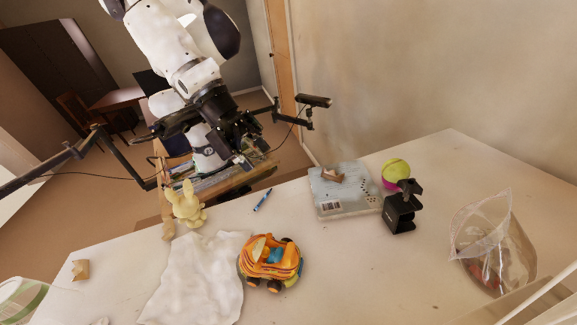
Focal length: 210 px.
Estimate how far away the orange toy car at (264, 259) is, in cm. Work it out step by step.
Real span ≈ 12.1 cm
Opposite edges: (240, 253), (301, 270)
Apparent span = √((301 − 240)² + (270 − 253)²) = 63 px
Depth = focal length × real span / apparent span = 210 × 12.1 / 63 = 40.3 cm
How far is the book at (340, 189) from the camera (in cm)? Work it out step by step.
Real span ≈ 16.0 cm
Opposite edges: (313, 194), (375, 184)
Apparent span = √((375 − 313)² + (194 − 184)²) = 63 px
Depth = focal length × real span / apparent span = 210 × 16.0 / 63 = 53.3 cm
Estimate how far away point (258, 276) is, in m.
0.378
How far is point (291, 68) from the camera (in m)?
2.165
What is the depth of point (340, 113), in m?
1.413
